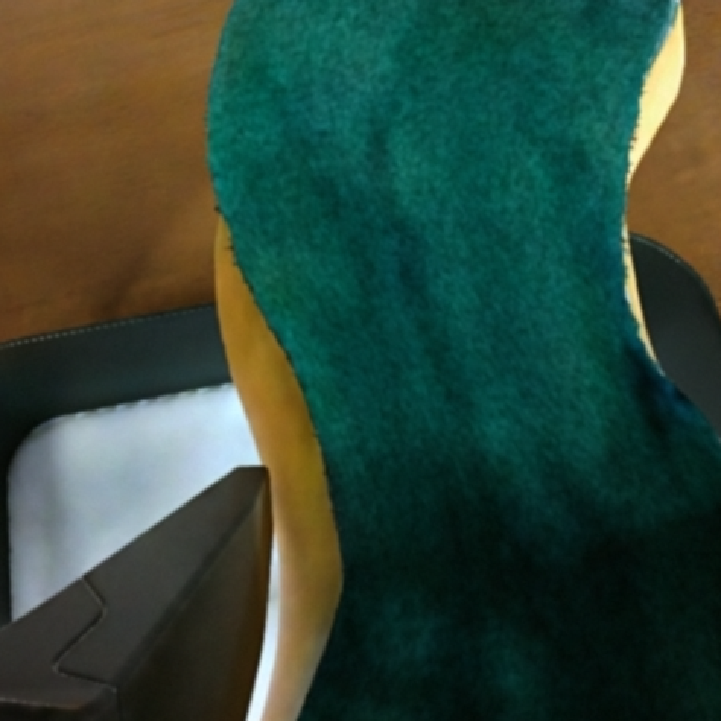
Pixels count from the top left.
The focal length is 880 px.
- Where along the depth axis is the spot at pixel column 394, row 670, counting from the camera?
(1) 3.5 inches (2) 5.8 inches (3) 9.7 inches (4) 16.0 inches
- (1)
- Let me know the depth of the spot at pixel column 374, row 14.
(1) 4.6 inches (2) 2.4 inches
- (1)
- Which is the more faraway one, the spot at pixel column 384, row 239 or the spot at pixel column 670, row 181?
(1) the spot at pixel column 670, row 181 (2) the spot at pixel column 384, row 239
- (1)
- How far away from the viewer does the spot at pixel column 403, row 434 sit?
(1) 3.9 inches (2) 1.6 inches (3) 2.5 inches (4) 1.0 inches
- (1)
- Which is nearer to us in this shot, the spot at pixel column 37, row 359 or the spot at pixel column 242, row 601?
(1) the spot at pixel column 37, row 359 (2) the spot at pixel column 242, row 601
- (2)
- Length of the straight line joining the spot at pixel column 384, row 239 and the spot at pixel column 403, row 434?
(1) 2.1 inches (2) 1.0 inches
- (2)
